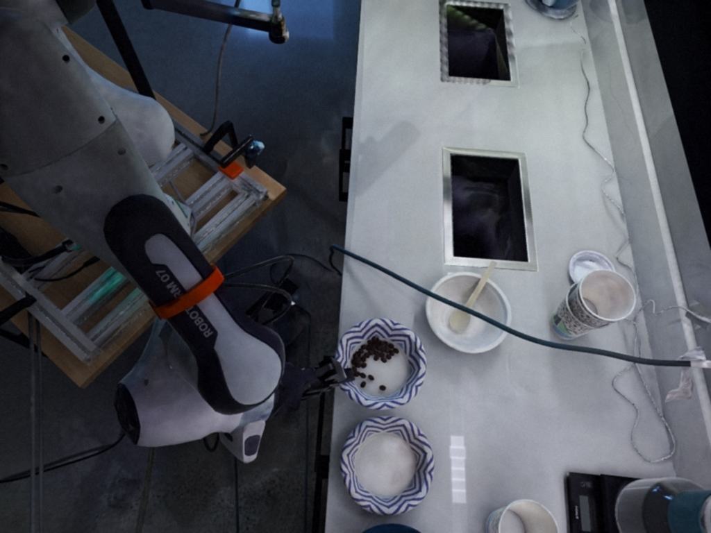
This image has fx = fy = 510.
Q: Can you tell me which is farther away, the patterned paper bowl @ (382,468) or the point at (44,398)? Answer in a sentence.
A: The point at (44,398) is the more distant one.
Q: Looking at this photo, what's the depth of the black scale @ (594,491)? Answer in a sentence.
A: I'd say 83.3 cm.
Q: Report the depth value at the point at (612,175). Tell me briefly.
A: Somewhere near 111.5 cm.
